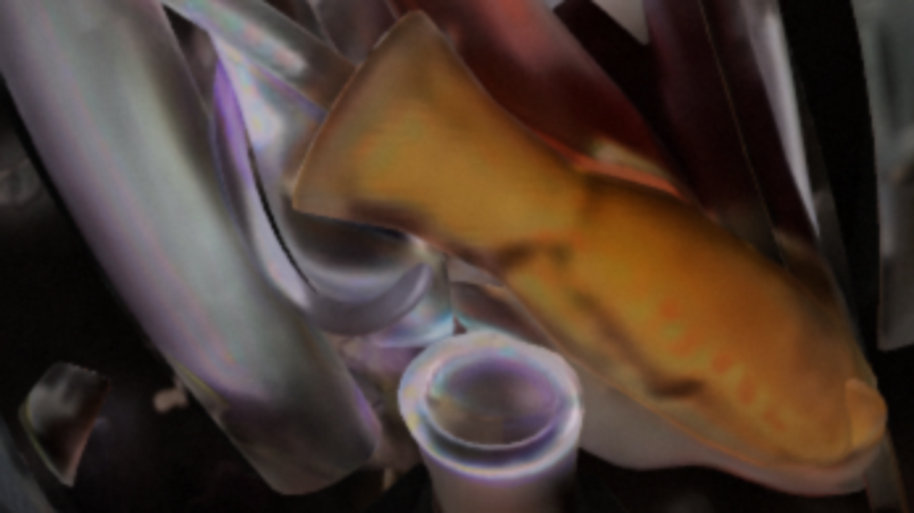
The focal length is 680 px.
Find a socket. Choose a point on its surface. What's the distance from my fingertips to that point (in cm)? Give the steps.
Where the fingertips would meet: pixel (504, 497), depth ≈ 11.2 cm
Socket: pixel (504, 498), depth ≈ 10.1 cm
Ahead = object depth - fingertip depth = 10.1 - 11.2 = -1.1 cm
Right of the fingertips ≈ 0.1 cm
Down from the fingertips ≈ -0.3 cm
Straight-line distance = √(ahead² + right² + down²) = √((-1.1)² + 0.1² + (-0.3)²) = 1.1 cm
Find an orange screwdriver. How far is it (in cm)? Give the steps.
Position in the image: (680, 285)
Edge pixels: (313, 212), (426, 14)
Apparent span = √((426 - 313)² + (212 - 14)²) = 228 px
True span ≈ 2.2 cm
Distance from the camera = focal length × true span / apparent span = 680 × 2.2 / 228 = 6.6 cm
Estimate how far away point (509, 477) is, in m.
0.093
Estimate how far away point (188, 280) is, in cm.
8.2
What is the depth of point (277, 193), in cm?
7.6
